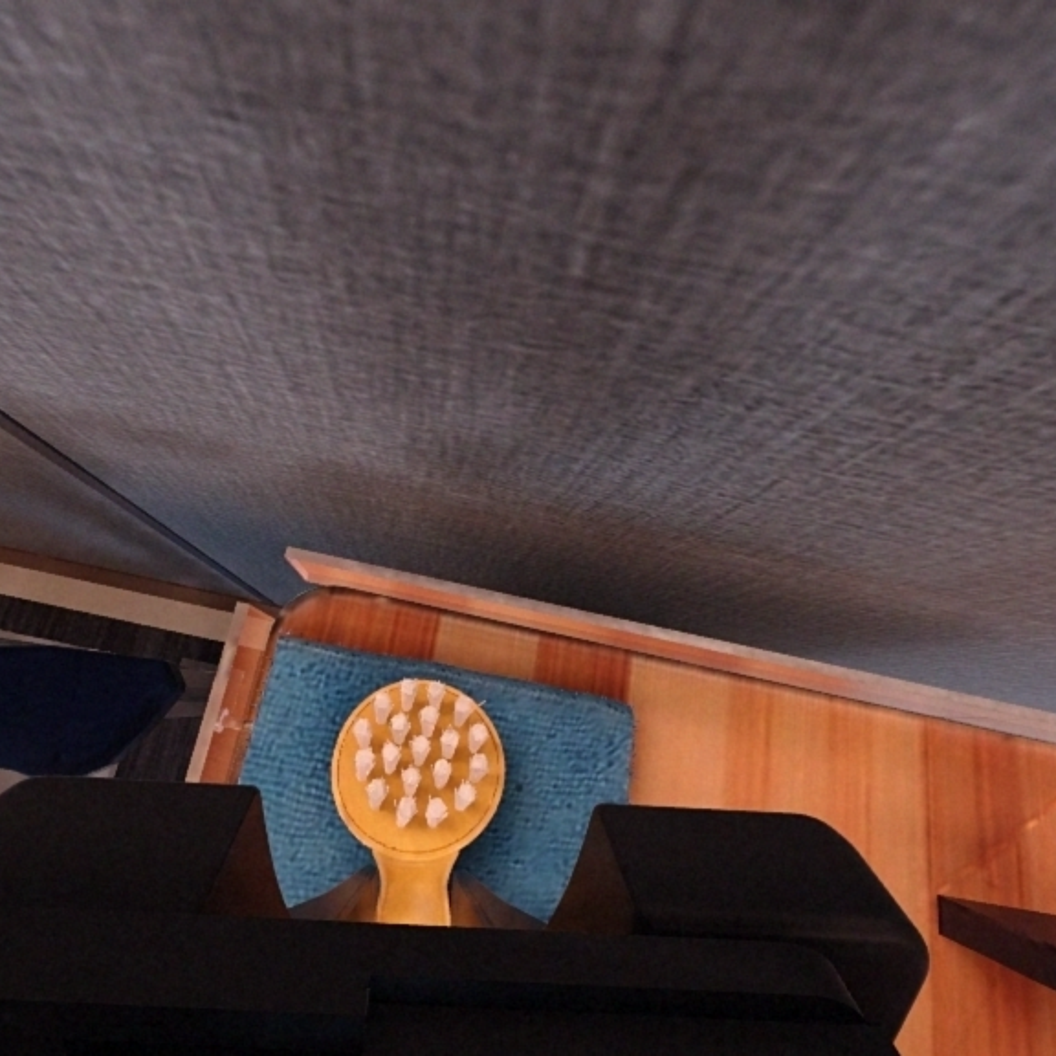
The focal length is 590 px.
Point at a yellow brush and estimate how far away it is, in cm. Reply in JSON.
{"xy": [433, 803], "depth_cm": 12.2}
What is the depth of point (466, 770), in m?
0.14
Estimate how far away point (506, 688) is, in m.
0.17
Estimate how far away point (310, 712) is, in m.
0.17
